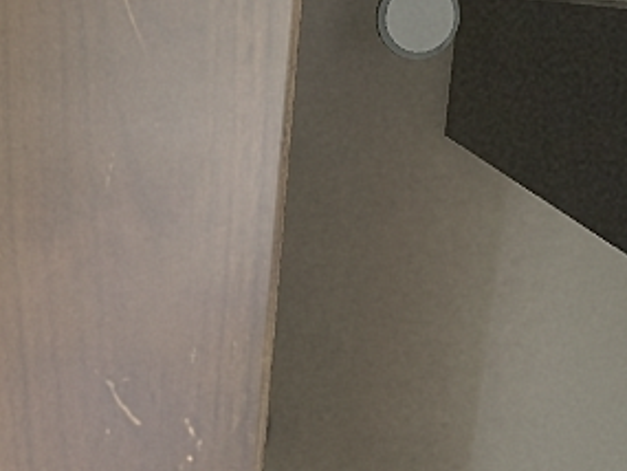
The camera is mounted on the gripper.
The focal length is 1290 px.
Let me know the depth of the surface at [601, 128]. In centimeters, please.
85.6
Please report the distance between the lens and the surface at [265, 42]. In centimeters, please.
44.3
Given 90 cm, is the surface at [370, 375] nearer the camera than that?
no
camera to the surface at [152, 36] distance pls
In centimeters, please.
43.8
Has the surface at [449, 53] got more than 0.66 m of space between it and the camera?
yes
